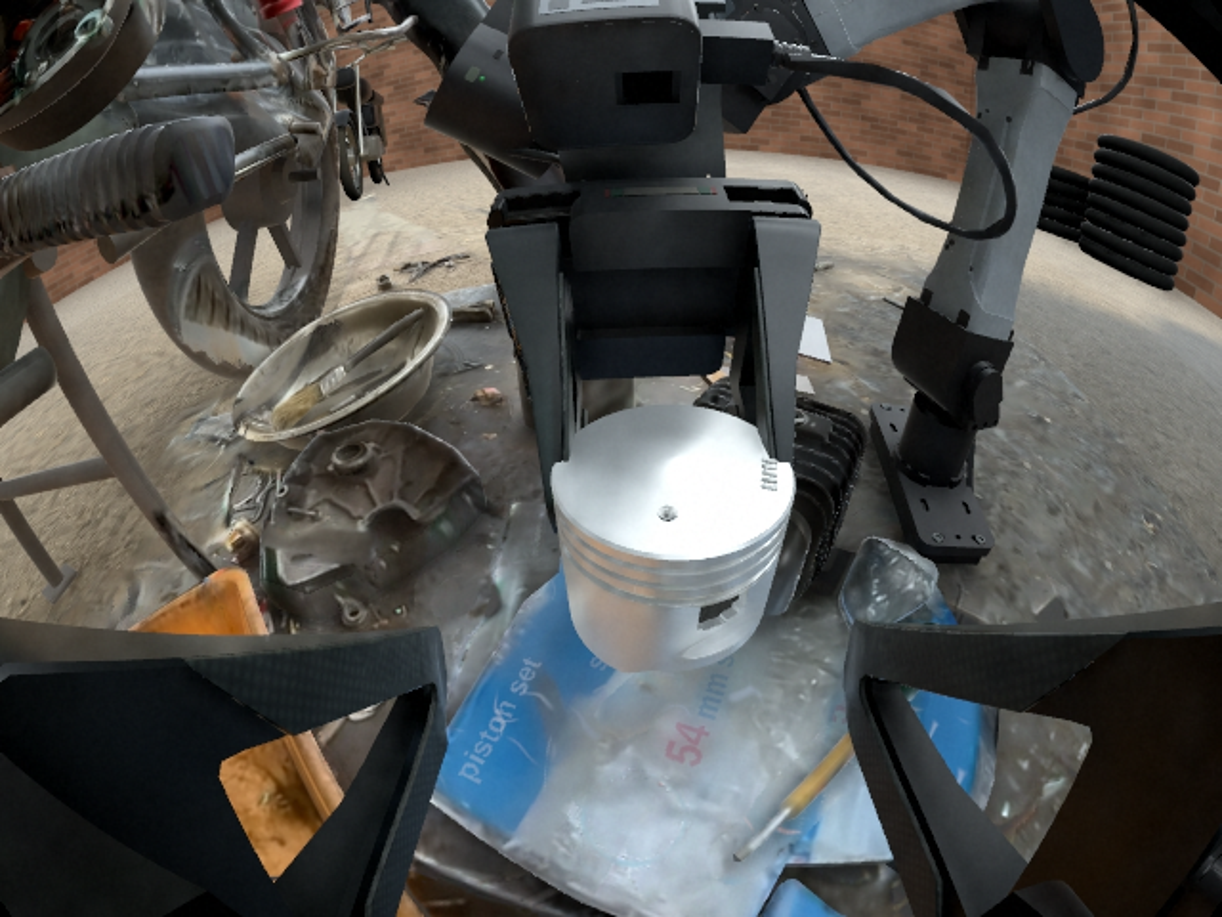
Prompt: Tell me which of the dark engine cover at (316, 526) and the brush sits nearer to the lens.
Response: the dark engine cover

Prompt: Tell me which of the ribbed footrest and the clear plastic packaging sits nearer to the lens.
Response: the ribbed footrest

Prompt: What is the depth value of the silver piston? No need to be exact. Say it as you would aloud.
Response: ten centimetres

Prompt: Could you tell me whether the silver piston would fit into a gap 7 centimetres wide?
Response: yes

